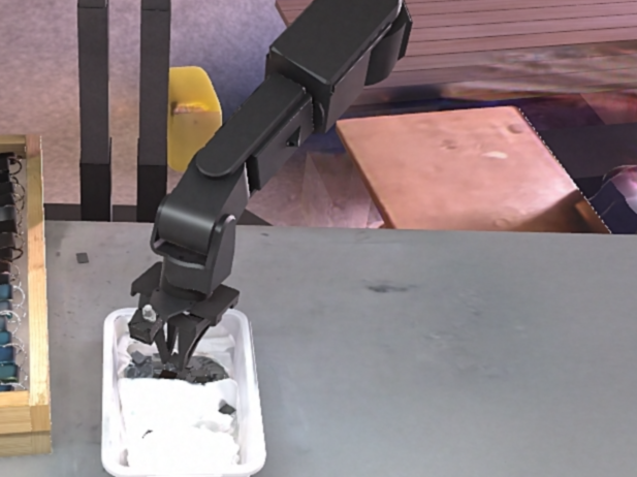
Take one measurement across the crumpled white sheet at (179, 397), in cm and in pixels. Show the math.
Actual size ≈ 12.9 cm
Opposite edges: (121, 399), (237, 396)
Size in the image = √((237 − 121)² + (399 − 396)²) = 116 px
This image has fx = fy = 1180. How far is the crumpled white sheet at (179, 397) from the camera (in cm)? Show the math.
Distance = focal length × actual size / size in the image = 1180 × 12.9 / 116 = 131.2 cm
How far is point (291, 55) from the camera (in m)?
1.25
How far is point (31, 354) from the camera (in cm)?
124.4
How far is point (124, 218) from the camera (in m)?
2.40
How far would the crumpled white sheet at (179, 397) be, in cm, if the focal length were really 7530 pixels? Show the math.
Distance = focal length × actual size / size in the image = 7530 × 12.9 / 116 = 837.4 cm
